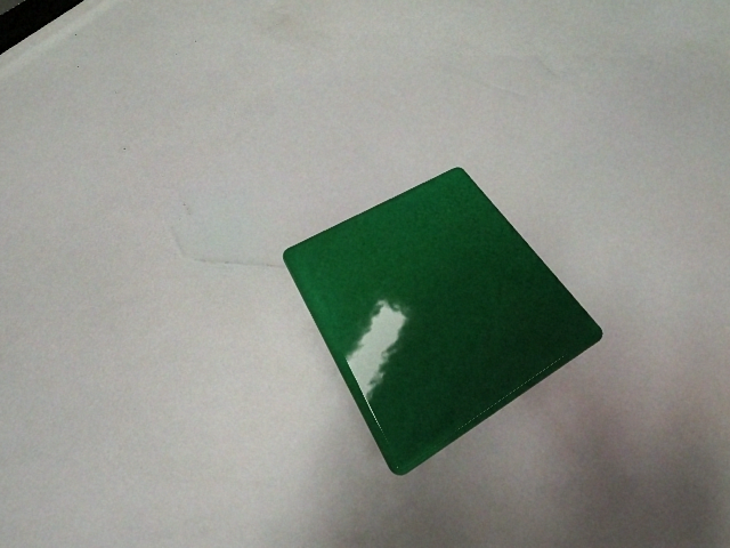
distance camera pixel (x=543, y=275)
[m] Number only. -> 0.056
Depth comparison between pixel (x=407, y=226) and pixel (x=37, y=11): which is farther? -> pixel (x=37, y=11)
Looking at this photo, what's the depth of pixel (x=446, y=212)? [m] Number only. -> 0.062
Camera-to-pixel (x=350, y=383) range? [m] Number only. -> 0.050
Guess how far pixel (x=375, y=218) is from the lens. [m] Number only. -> 0.061
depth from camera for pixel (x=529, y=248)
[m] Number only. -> 0.059
